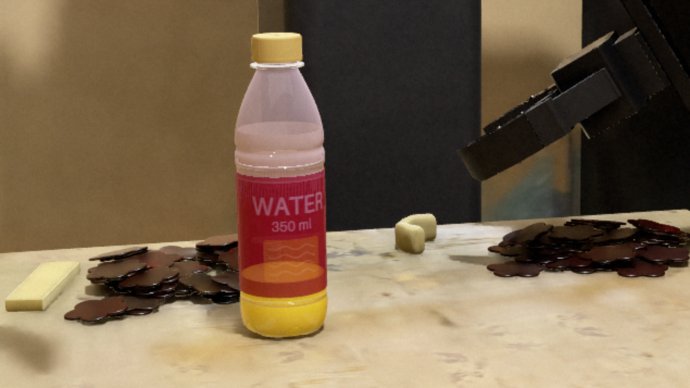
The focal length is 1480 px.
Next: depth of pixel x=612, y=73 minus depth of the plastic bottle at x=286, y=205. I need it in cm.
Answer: The gap is 13.9cm.
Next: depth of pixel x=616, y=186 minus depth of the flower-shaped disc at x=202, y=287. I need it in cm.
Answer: The gap is 79.0cm.
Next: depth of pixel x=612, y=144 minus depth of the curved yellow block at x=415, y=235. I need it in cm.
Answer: The gap is 68.5cm.
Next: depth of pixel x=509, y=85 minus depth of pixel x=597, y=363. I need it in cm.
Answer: The gap is 96.0cm.
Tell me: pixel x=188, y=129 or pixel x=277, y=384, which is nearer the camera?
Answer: pixel x=277, y=384
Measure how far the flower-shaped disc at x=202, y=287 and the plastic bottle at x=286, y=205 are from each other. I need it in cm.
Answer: 13.1cm
